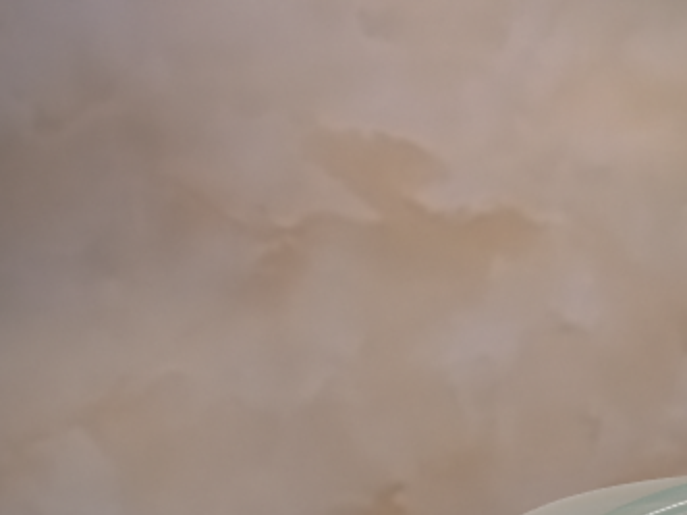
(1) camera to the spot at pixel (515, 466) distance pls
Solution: 8.0 inches
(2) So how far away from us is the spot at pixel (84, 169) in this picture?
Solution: 8.5 inches
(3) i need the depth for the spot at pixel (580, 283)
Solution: 8.3 inches
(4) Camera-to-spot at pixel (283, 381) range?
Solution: 8.2 inches
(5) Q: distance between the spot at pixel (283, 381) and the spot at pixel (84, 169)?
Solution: 2.3 inches
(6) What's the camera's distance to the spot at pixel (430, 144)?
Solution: 8.5 inches
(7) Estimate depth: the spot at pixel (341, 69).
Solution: 8.6 inches
